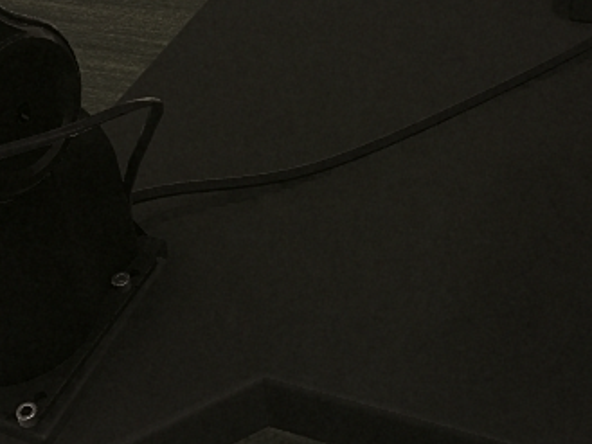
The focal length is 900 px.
From the camera, how far is point <355, 421>, in m? Just the number. -> 0.363
From the camera, how far is point <202, 132>, in m? Just the number. -> 0.496
From the camera, how far is point <398, 333>, in m? Just the number. -> 0.381
From the camera, how far is point <402, 204>, in m? Just the number. -> 0.440
From the camera, how far is point <20, 281>, in m? Just the number. -> 0.327
